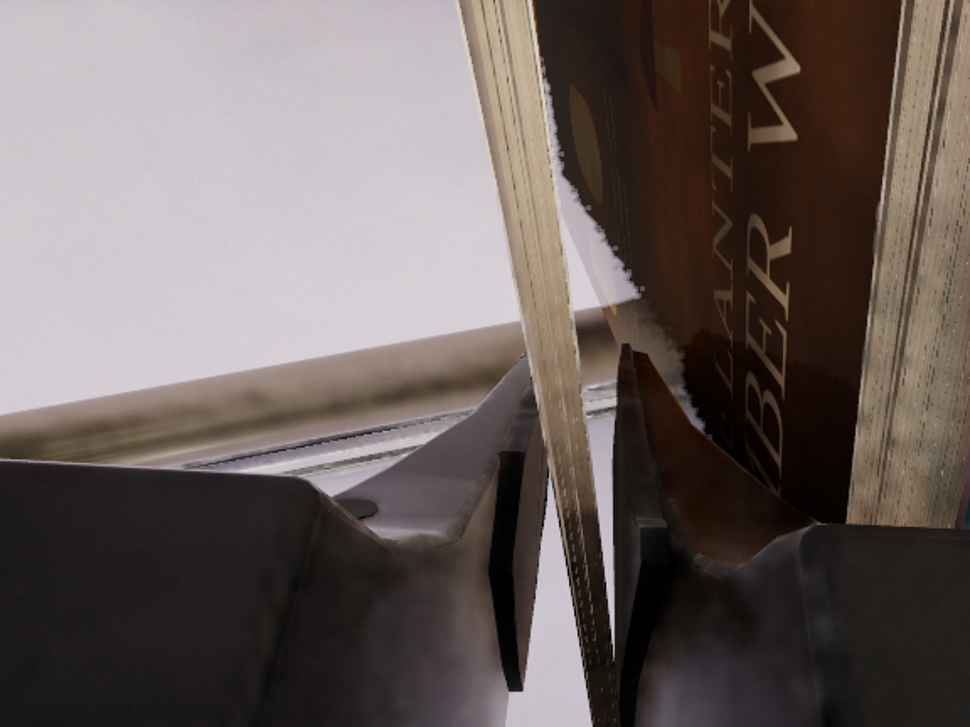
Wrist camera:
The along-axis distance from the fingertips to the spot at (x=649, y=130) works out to 2 centimeters.
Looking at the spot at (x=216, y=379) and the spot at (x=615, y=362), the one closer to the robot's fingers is the spot at (x=615, y=362).
